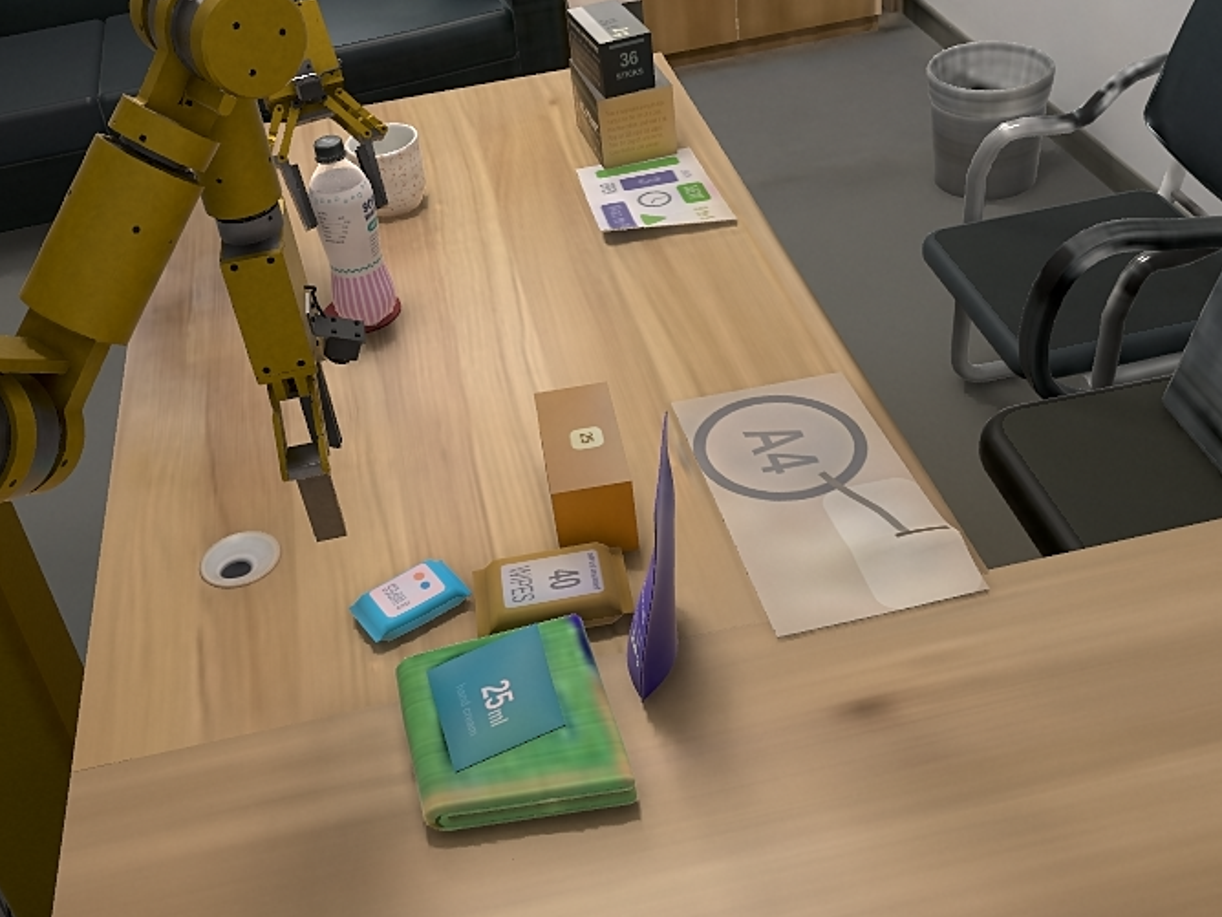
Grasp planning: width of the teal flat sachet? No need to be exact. 0.1 meters
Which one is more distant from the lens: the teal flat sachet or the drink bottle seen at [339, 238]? the drink bottle
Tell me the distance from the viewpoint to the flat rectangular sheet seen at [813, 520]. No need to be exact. 1.3 meters
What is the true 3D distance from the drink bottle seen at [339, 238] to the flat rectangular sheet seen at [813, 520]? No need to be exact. 0.6 meters
